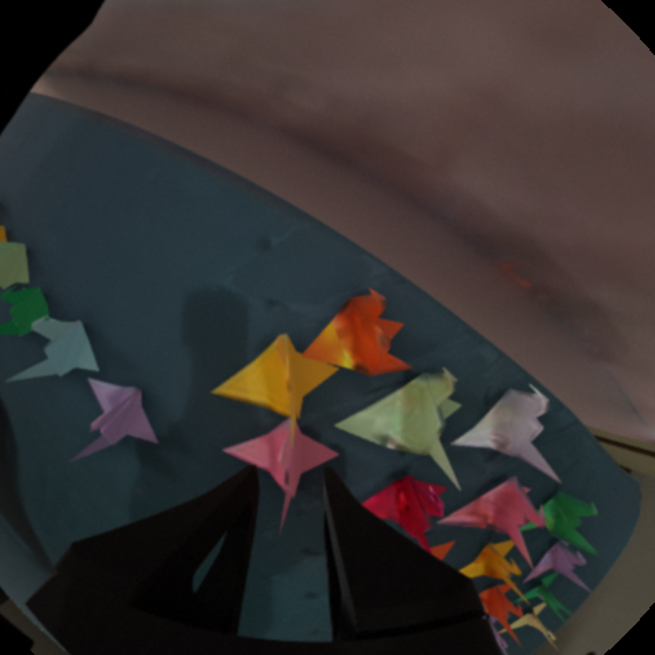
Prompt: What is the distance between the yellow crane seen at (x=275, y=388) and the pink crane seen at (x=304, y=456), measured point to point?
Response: Approx. 3.6 cm.

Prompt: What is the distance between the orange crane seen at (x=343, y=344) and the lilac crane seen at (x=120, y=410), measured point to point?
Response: Approx. 11.3 cm.

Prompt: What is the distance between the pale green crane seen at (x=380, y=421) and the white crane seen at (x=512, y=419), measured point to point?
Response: Approx. 7.2 cm.

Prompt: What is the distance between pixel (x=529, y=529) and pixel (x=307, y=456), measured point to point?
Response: Approx. 15.7 cm.

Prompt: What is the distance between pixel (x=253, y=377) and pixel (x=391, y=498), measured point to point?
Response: Approx. 9.2 cm.

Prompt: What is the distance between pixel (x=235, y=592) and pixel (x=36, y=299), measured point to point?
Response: Approx. 19.6 cm.

